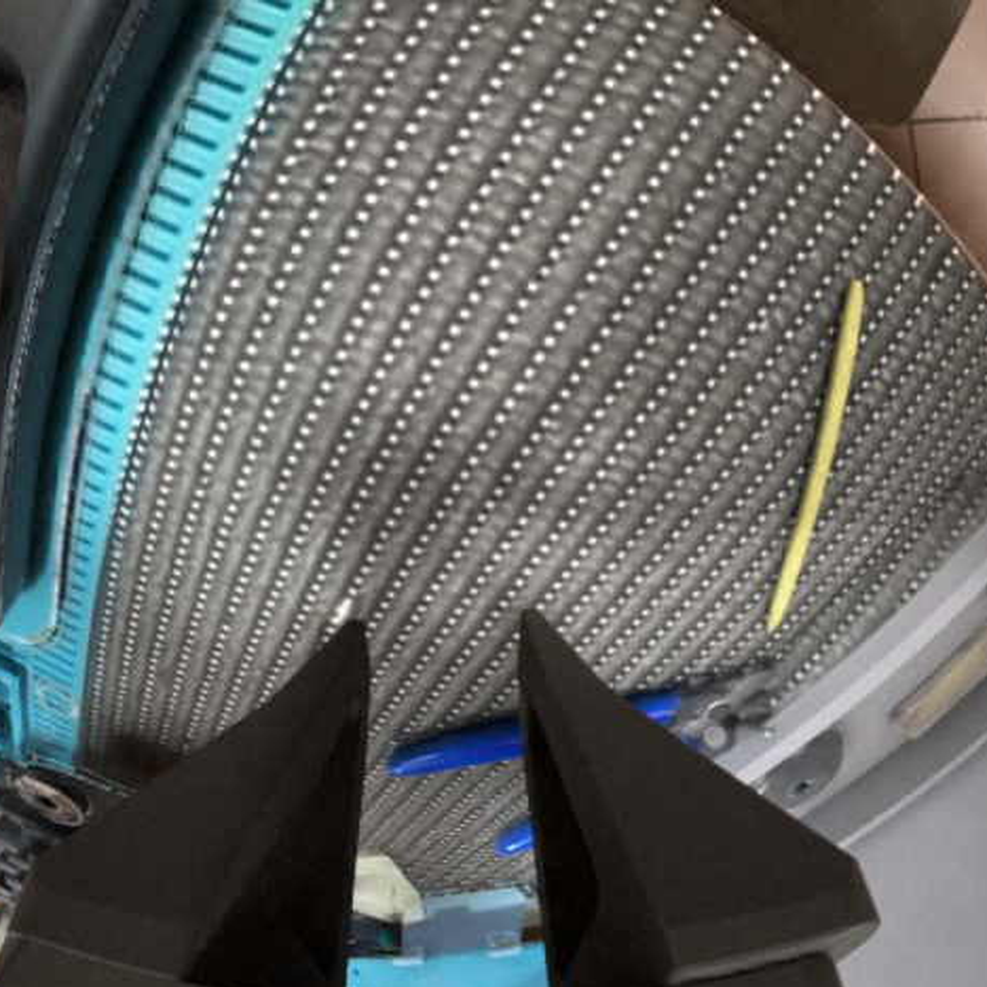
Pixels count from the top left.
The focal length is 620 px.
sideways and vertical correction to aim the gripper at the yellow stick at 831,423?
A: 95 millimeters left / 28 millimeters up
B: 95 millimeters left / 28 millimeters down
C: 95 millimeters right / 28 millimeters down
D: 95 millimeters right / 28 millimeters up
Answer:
D
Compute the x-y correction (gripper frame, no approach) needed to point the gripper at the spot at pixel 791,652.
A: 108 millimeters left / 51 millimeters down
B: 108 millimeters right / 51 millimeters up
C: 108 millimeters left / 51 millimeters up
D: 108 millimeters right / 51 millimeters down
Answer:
D
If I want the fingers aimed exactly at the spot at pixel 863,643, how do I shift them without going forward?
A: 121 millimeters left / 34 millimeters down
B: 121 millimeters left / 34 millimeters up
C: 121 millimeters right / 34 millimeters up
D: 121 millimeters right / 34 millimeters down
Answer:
D
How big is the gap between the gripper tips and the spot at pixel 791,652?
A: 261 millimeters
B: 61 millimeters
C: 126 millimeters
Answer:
C
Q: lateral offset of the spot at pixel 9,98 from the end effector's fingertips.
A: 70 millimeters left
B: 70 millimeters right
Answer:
A
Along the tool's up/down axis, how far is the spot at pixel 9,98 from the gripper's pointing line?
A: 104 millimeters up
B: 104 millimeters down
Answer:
A
